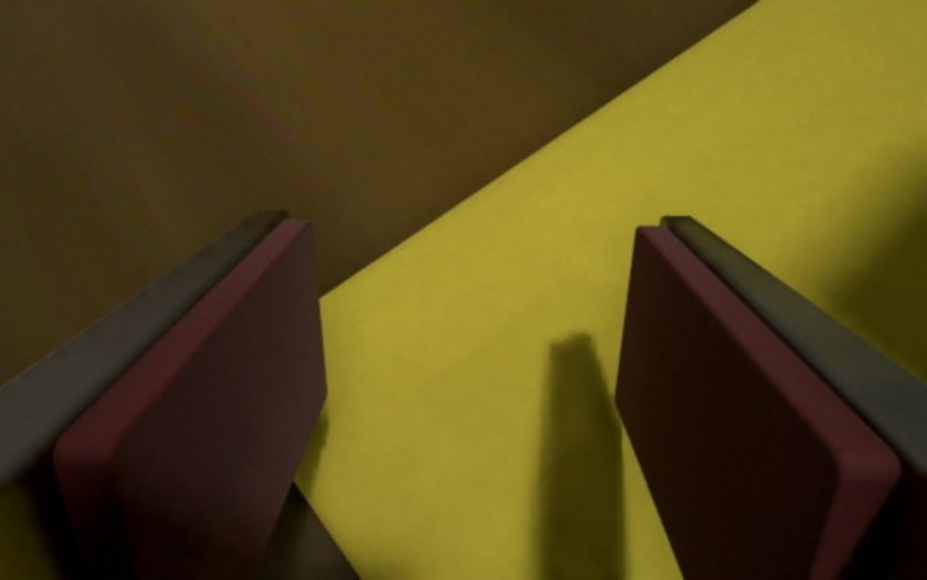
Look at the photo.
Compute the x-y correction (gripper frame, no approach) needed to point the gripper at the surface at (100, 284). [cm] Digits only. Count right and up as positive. -6.7, -1.0
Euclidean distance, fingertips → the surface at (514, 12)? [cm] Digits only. 10.1
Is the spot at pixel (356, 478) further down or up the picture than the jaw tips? down
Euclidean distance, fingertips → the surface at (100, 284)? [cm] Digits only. 7.5
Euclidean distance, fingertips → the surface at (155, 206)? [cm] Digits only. 7.8
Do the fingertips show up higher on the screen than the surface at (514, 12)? no
